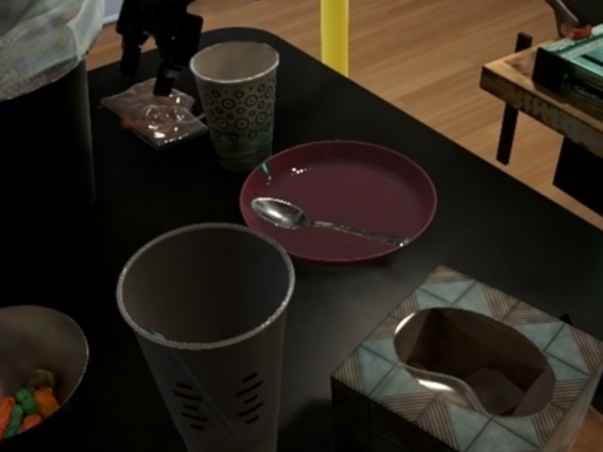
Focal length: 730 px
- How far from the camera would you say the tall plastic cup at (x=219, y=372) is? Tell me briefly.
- Around 38.2 cm.
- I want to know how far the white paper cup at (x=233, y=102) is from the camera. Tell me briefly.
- The white paper cup at (x=233, y=102) sits about 70.7 cm away.
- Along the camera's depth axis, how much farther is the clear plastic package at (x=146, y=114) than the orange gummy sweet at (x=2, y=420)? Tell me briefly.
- Close to 30.3 cm.
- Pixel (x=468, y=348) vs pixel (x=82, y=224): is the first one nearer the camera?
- yep
